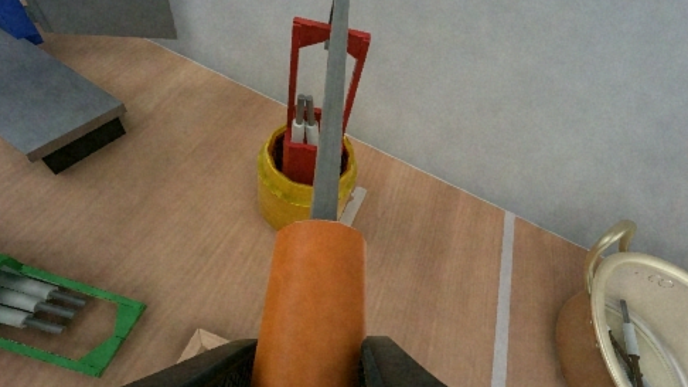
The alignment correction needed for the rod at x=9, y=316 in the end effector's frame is 20.2 cm left and 3.2 cm down.
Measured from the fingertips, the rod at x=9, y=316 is 24.0 cm away.
